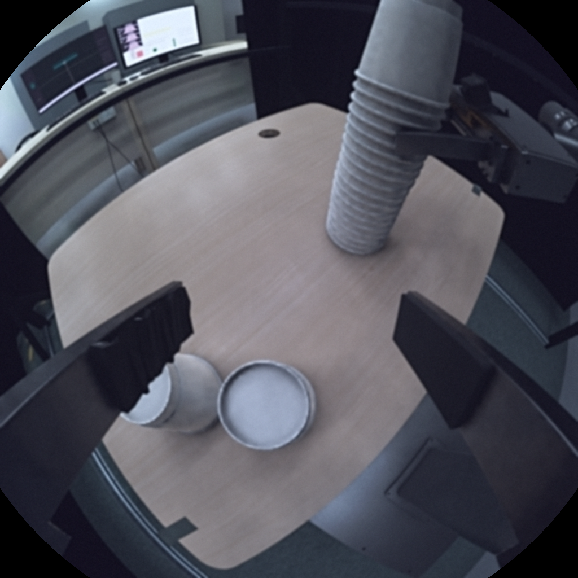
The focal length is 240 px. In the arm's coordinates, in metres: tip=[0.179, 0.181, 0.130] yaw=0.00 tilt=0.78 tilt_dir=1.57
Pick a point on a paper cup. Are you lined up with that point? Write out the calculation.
Paper cup: pixel (404, 43)
Going straight down, the gripper lands at: (291, 368)
Offset right in the image ≈ 0.070 m
Offset up in the image ≈ 0.163 m
Image right, in the arm's axes = (cos(yaw), sin(yaw)) = (cos(0.00), sin(0.00)) = (1.000, 0.000)
Image up, in the arm's axes = (-sin(yaw), cos(yaw)) = (0.000, 1.000)
Move = offset right * image right + offset up * image up = 0.070 * (1.000, 0.000) + 0.163 * (0.000, 1.000) = (0.070, 0.163) m
New position = tip + move = (0.179, 0.181) + (0.070, 0.163) = (0.249, 0.344) m
Length of the move = sqrt(0.070^2 + 0.163^2) = 0.177 m
Lined up (within 0.02 m)? 0.177 >= 0.02, so no
